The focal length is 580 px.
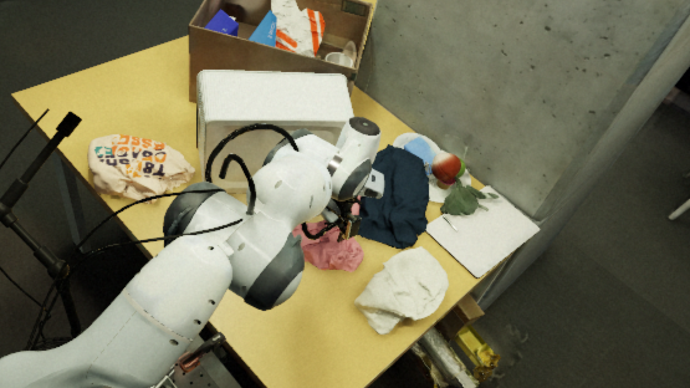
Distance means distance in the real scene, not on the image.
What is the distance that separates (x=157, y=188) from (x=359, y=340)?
62.8 cm

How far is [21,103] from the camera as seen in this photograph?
1.593 metres

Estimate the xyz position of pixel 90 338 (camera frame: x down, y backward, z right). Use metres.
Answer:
(0.174, -0.681, -0.306)

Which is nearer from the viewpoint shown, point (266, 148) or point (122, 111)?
point (266, 148)

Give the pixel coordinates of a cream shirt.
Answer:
(157,174)

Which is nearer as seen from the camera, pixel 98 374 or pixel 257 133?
pixel 98 374

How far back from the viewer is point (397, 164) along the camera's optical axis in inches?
64.15

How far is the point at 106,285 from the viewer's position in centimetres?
208.1

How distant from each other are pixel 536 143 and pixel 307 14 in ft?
2.539

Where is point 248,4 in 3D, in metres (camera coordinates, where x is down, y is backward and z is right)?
(-0.615, -1.869, -0.315)

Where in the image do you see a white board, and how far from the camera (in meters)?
(504, 234), 1.619 meters

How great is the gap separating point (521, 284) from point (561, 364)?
1.218 feet

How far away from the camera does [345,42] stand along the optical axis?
1.918 metres

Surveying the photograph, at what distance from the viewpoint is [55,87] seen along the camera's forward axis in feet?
5.453

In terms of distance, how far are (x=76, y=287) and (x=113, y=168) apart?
850 millimetres

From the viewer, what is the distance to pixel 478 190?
1685 mm

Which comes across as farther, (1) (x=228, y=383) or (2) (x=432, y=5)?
(2) (x=432, y=5)

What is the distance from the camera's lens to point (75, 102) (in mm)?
1638

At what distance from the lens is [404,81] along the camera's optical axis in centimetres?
179.3

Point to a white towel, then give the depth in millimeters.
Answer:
(405, 272), 1400 millimeters
